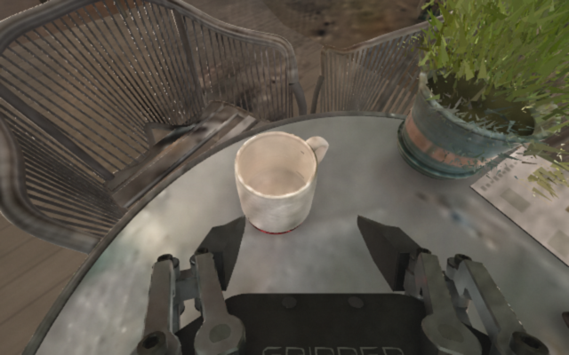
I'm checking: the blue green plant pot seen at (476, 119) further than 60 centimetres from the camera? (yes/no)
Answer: No.
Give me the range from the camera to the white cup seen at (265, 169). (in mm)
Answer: It's 314 millimetres away.
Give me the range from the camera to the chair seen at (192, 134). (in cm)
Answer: 73.2 centimetres, roughly.
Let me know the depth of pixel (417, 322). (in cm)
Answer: It's about 6.1 centimetres away.
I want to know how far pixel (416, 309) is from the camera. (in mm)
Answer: It's about 65 millimetres away.
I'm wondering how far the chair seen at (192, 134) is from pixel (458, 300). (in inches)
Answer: The distance is about 30.1 inches.
